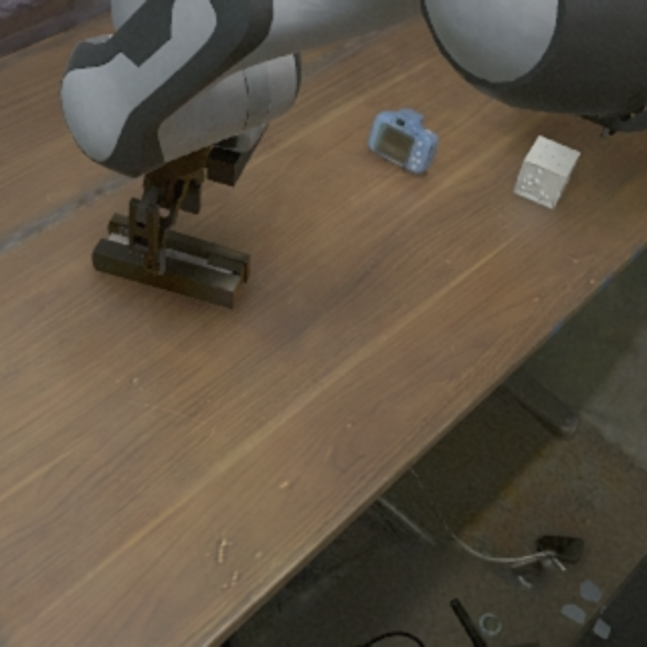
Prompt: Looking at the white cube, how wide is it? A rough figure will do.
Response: 2 inches

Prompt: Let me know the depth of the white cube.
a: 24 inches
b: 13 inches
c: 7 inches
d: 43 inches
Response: d: 43 inches

